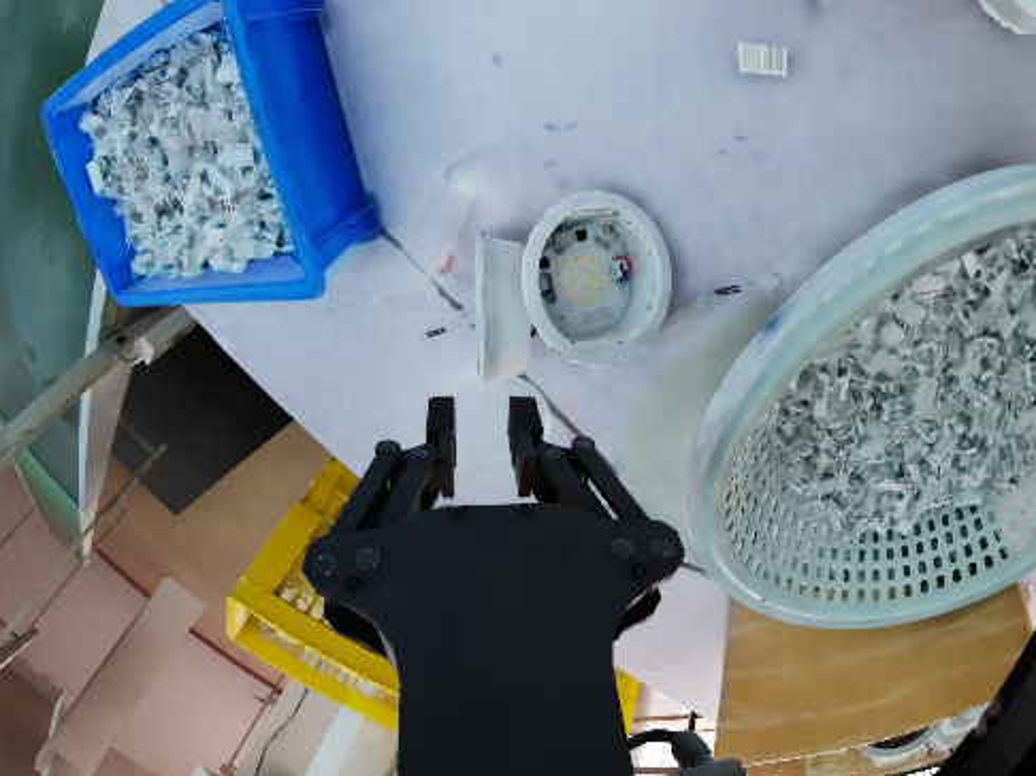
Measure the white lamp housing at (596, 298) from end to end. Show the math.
Actual span ~ 7.3 cm
Endpoints: (596, 190), (596, 366)
Apparent span = 366 - 190 = 176 px
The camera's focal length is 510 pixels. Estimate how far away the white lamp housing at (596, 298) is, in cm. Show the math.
Depth = focal length * actual span / apparent span = 510 * 7.3 / 176 = 21.2 cm
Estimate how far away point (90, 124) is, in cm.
23.7
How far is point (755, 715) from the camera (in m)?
0.232
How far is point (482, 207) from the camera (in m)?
0.240
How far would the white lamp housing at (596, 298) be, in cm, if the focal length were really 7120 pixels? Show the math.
Depth = focal length * actual span / apparent span = 7120 * 7.3 / 176 = 295.3 cm
